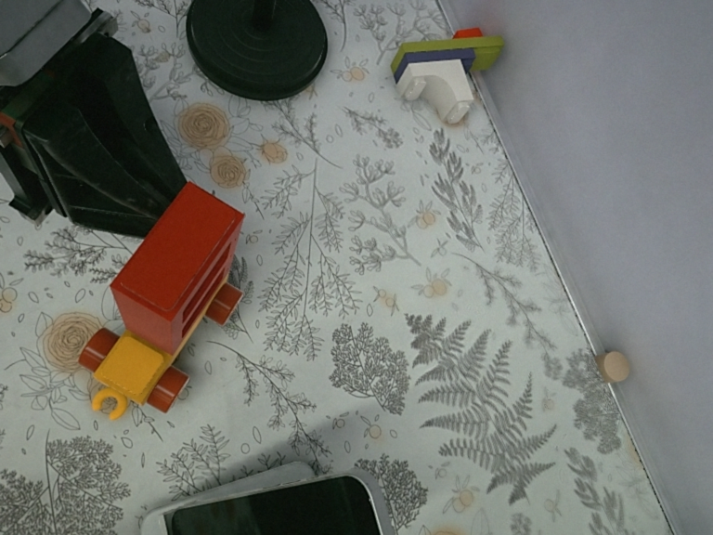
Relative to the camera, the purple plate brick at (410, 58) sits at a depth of 48.1 centimetres.
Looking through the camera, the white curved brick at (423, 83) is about 48.2 centimetres away.
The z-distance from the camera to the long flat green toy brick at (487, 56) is 51.4 centimetres.
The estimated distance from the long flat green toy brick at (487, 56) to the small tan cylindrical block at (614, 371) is 28.6 centimetres.
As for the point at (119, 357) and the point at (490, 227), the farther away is the point at (490, 227).
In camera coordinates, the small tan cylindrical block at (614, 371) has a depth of 47.7 centimetres.
